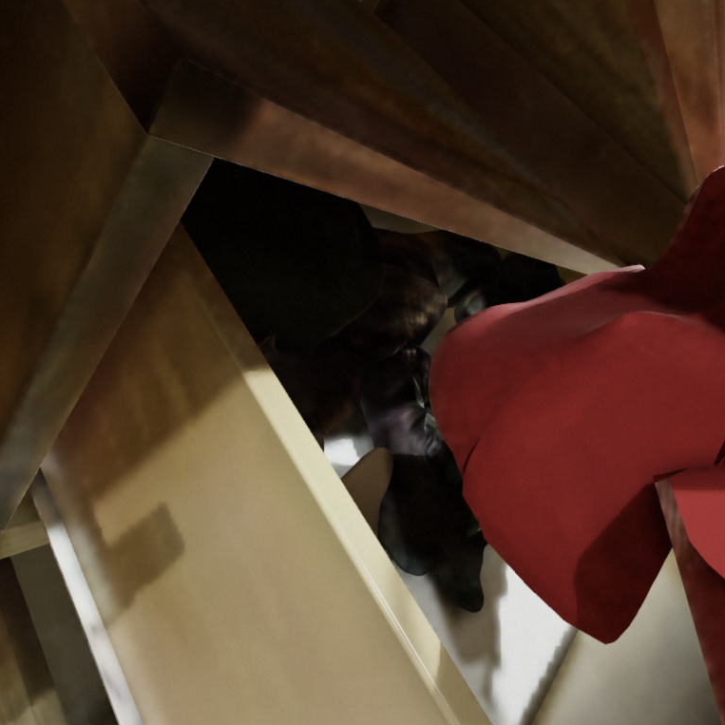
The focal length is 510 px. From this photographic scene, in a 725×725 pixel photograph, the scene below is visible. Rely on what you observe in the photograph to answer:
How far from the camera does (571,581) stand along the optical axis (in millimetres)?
140

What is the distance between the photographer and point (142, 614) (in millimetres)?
197

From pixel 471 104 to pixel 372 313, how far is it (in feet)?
4.462

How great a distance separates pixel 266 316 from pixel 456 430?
156mm

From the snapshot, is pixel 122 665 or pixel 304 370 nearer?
pixel 122 665

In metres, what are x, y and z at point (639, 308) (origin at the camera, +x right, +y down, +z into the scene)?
(0.084, -0.016, 0.154)

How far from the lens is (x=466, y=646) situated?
32.6 cm

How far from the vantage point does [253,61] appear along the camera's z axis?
0.143m

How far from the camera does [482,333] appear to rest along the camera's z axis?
0.191 metres

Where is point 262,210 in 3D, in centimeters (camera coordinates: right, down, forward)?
(-6.0, -9.1, 30.2)

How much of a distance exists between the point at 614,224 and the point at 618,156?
171mm

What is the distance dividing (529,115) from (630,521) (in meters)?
1.525

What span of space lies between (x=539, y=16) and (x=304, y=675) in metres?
0.865

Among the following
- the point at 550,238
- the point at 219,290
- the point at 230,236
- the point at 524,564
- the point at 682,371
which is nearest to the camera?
the point at 682,371

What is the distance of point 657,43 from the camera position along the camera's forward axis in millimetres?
163

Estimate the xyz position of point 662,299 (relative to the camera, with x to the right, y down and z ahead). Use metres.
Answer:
(0.091, -0.019, 0.153)

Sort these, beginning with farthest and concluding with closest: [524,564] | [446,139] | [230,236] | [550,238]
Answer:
[550,238] > [446,139] > [230,236] > [524,564]

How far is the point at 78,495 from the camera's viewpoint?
22.1 cm

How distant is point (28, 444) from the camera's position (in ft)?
0.638

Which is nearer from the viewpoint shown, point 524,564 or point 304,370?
point 524,564

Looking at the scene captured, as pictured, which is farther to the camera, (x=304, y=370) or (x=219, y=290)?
(x=304, y=370)

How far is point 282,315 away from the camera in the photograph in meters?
0.303

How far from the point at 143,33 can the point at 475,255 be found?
0.537 meters
